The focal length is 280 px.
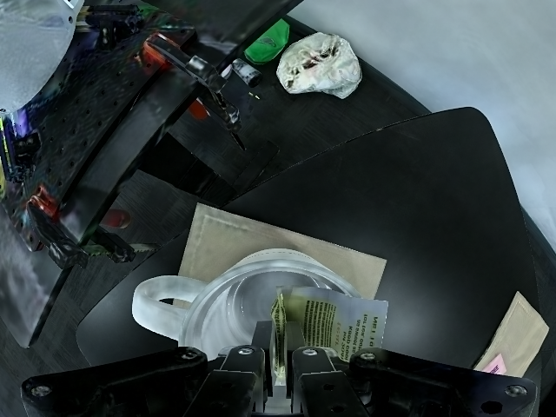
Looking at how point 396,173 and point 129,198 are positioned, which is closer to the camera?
point 396,173

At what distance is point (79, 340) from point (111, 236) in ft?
0.423

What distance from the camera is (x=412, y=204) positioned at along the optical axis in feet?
0.751

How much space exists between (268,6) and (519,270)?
40.5cm

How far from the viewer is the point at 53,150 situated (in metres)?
0.230

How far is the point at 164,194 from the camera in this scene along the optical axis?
1.226 m

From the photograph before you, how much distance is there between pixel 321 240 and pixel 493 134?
0.228 m

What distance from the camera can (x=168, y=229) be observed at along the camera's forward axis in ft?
3.980

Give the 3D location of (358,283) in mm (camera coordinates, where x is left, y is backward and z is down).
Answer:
(-67, -220, 63)

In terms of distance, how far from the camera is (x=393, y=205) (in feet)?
0.751

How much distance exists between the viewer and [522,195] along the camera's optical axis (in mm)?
1047

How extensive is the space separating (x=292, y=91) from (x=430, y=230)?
1.083m

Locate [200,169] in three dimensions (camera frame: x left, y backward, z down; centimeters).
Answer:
(17.5, -60.8, -8.7)

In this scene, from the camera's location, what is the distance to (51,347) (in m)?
1.164

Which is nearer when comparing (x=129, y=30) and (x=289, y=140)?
(x=129, y=30)

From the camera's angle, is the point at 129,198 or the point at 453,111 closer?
the point at 453,111

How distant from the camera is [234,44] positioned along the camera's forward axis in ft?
0.816
